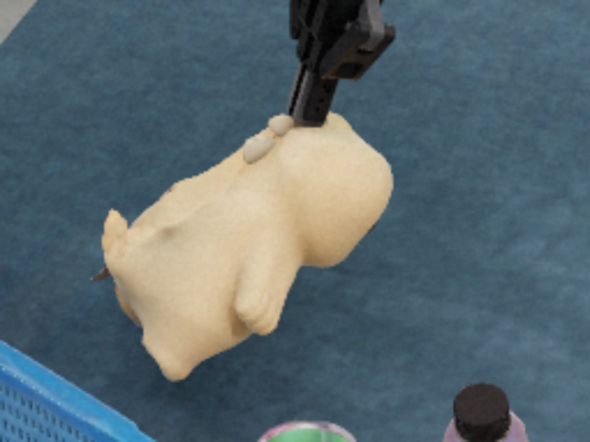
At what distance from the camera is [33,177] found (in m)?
1.602

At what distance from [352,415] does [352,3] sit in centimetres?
29.8

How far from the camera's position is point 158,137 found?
1614 millimetres

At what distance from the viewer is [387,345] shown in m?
1.427

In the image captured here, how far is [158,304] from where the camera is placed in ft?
4.311

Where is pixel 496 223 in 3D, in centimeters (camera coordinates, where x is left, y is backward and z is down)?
(-14.8, -149.5, 0.2)

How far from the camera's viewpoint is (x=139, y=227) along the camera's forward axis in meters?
1.329

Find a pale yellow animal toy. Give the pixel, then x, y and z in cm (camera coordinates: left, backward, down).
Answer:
(186, 251), at (7.0, -131.1, 1.9)

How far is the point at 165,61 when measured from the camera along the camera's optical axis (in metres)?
1.678

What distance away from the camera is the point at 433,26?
65.39 inches

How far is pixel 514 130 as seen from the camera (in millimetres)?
1562

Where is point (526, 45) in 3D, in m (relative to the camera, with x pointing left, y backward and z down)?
(-0.186, -1.629, -0.141)
